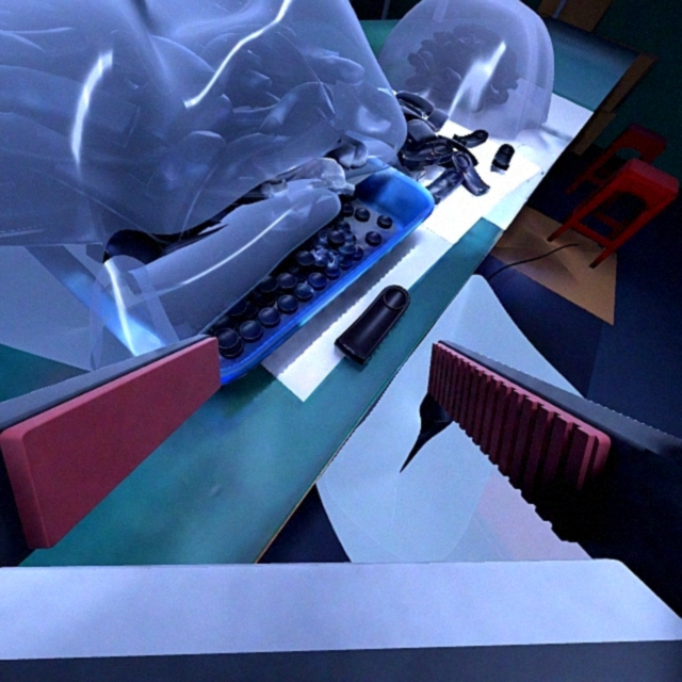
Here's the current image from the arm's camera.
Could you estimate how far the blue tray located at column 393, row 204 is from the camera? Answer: ~28.2 cm
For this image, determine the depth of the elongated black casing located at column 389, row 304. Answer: ~21.9 cm
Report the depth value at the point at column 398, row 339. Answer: ~21.4 cm
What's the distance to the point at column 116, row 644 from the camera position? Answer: ~1.6 cm
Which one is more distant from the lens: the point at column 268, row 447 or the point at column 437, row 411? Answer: The point at column 437, row 411
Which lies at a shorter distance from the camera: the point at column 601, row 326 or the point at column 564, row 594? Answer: The point at column 564, row 594
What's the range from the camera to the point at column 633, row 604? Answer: ~1.9 cm
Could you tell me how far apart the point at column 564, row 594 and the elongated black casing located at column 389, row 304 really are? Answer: ~20.7 cm
